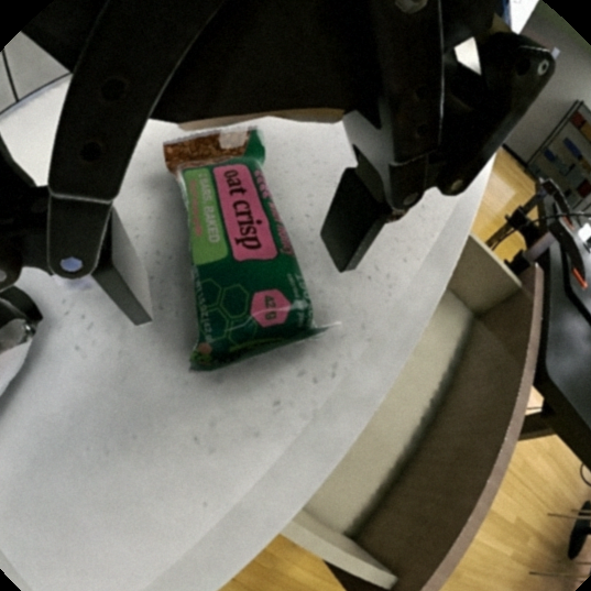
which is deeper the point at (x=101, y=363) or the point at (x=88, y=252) The point at (x=101, y=363)
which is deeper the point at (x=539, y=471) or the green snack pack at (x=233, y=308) The point at (x=539, y=471)
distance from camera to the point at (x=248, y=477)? Approx. 0.080 m
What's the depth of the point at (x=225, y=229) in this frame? Approx. 0.100 m
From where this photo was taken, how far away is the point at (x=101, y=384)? Approx. 0.083 m
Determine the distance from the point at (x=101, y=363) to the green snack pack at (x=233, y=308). Approx. 0.061 m
